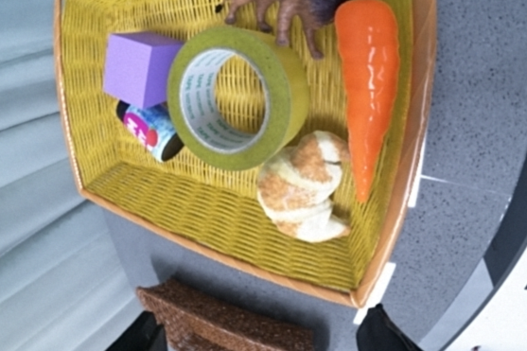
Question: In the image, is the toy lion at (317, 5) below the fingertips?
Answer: no

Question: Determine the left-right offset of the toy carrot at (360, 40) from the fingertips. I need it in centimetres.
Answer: 5.5 to the right

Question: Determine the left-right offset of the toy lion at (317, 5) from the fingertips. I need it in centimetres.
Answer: 3.6 to the right

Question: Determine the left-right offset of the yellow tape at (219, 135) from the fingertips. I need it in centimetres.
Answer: 3.3 to the left

